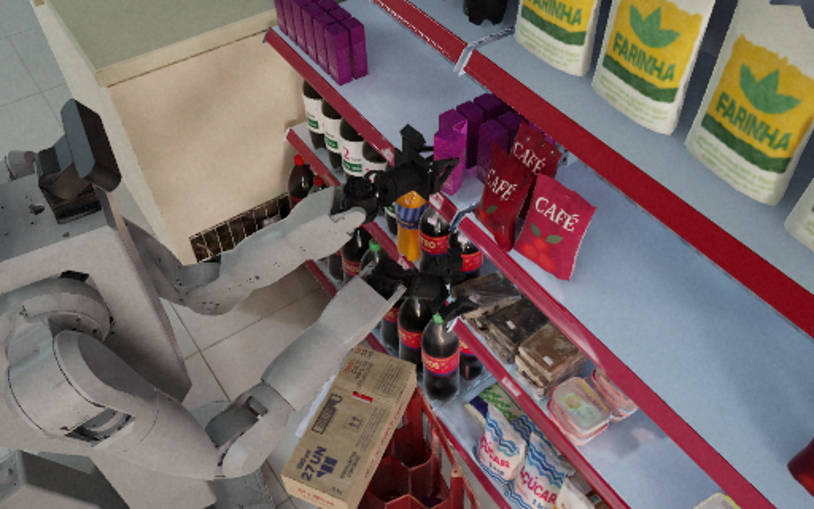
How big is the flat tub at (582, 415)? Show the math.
Real span ≈ 11.5 cm
Opposite edges: (561, 383), (598, 427)
Span in the image = √((598 − 561)² + (427 − 383)²) = 57 px
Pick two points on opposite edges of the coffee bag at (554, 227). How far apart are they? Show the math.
Real span ≈ 11.0 cm
Opposite edges: (526, 218), (583, 238)
Span in the image = √((583 − 526)² + (238 − 218)²) = 60 px
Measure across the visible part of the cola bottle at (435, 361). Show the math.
Real span ≈ 9.3 cm
Opposite edges: (422, 361), (459, 361)
Span in the image = 459 − 422 = 37 px
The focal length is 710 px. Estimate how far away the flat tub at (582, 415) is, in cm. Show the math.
Depth = focal length × real span / span in the image = 710 × 11.5 / 57 = 143.2 cm
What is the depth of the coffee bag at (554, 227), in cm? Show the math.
Depth = focal length × real span / span in the image = 710 × 11.0 / 60 = 130.2 cm
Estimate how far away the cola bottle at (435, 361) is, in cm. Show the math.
Depth = focal length × real span / span in the image = 710 × 9.3 / 37 = 178.5 cm
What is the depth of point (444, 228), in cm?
160.4
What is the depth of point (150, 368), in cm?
121.1
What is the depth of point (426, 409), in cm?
179.9
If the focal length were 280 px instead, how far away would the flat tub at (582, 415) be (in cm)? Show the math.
Depth = focal length × real span / span in the image = 280 × 11.5 / 57 = 56.5 cm
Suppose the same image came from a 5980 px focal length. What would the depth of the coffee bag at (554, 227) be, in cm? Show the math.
Depth = focal length × real span / span in the image = 5980 × 11.0 / 60 = 1096.3 cm
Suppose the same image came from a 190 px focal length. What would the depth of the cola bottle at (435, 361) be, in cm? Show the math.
Depth = focal length × real span / span in the image = 190 × 9.3 / 37 = 47.8 cm
